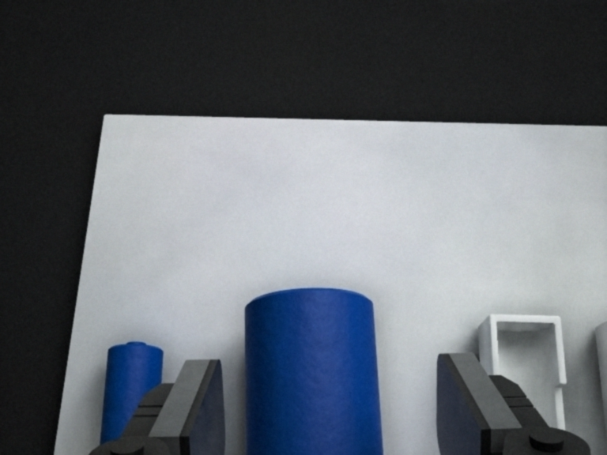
What's the distance from my viewpoint to pixel (470, 60)?
approximately 23.8 centimeters
What's the distance to pixel (549, 424) from the camera position?
approximately 18.6 centimeters
camera to pixel (308, 167) distance pls
approximately 21.9 centimeters
More than 40 centimeters between the camera and pixel (467, 36)? Reply YES or NO.
NO
Tell which is farther away: pixel (105, 319) or pixel (456, 89).
pixel (456, 89)
camera to pixel (585, 351) distance pls
approximately 19.8 centimeters
Please give distance of pixel (105, 319) from pixel (549, 424).
approximately 12.2 centimeters
